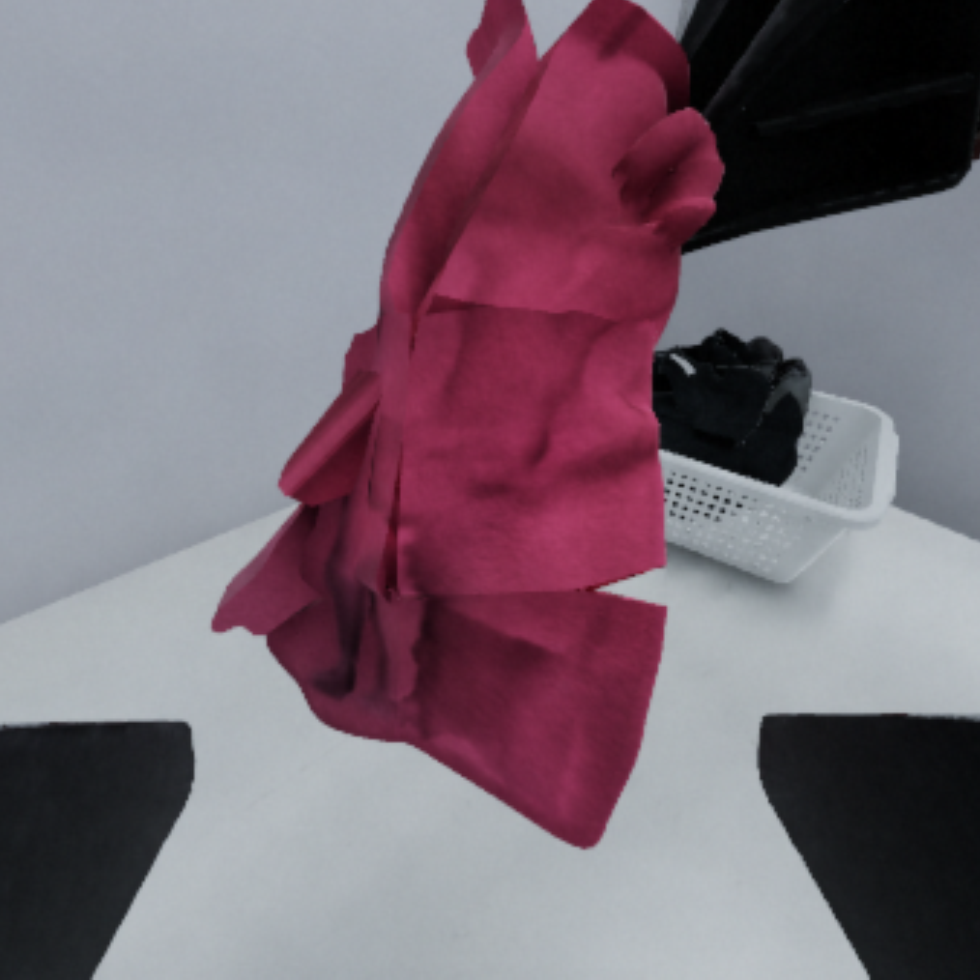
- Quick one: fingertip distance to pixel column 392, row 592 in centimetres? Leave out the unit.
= 7
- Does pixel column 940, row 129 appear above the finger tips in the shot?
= yes
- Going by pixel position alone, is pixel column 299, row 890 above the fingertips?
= no
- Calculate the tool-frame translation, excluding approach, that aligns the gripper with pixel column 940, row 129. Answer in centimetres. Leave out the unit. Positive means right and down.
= 12, -10
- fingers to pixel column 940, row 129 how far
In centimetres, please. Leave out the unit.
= 18
